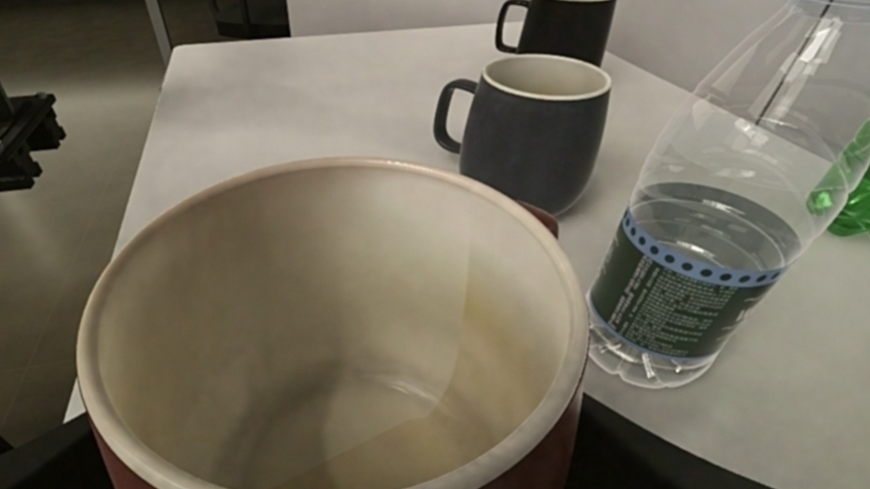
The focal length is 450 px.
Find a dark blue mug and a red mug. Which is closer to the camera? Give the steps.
Dark blue mug: at (519, 121), depth ≈ 26.6 cm
Red mug: at (417, 371), depth ≈ 15.0 cm
Compare the depths: 15.0 < 26.6
Closer: red mug
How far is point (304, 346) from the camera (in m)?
0.146
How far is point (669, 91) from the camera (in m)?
0.491
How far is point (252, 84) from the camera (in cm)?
52.0
